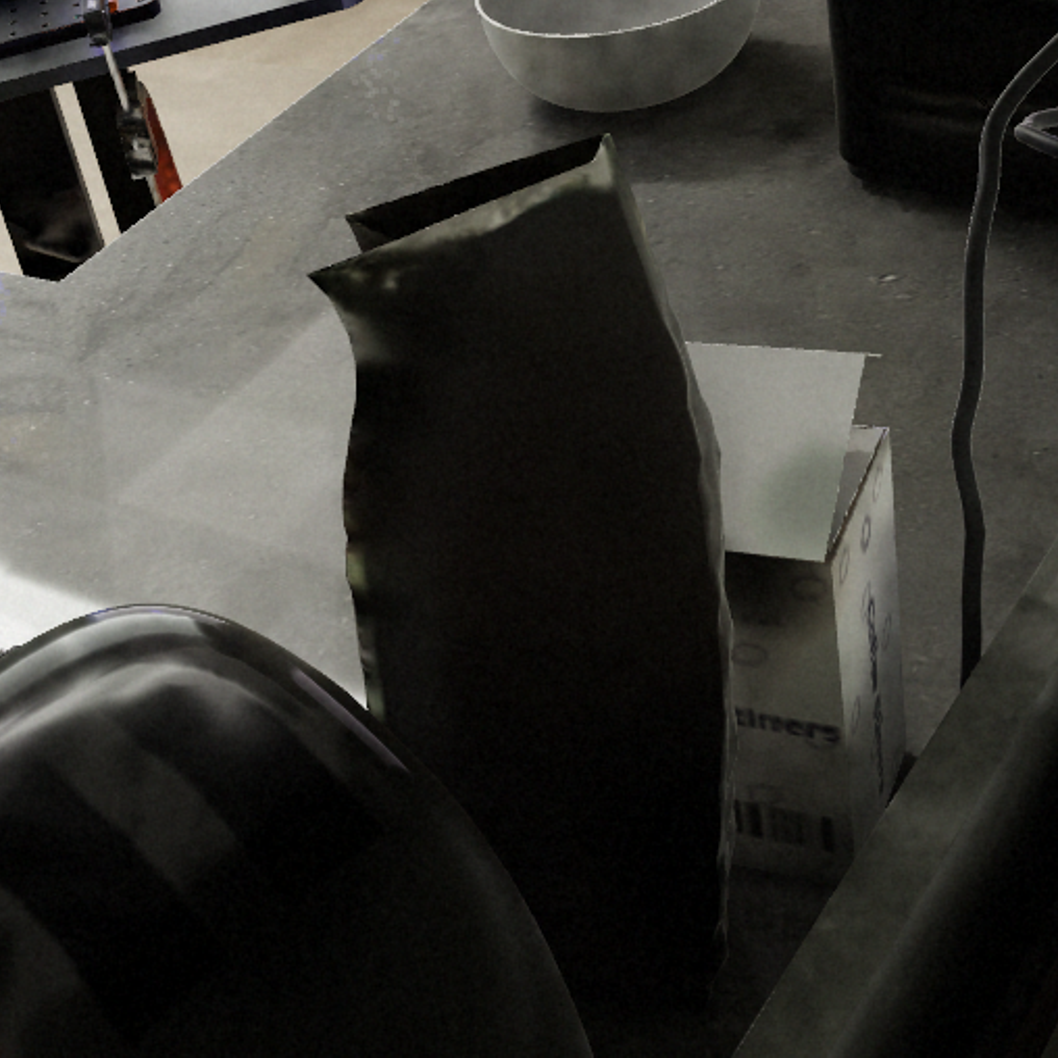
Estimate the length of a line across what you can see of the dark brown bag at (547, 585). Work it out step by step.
Actual size ≈ 10.9 cm
Edge pixels: (354, 611), (724, 562)
Size in the image = √((724 − 354)² + (611 − 562)²) = 373 px
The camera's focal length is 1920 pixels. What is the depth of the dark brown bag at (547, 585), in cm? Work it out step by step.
Depth = focal length × actual size / size in the image = 1920 × 10.9 / 373 = 56.1 cm
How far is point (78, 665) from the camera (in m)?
0.532
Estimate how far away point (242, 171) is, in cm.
119.2
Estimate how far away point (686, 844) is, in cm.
57.7
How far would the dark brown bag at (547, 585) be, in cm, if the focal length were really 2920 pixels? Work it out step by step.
Depth = focal length × actual size / size in the image = 2920 × 10.9 / 373 = 85.3 cm
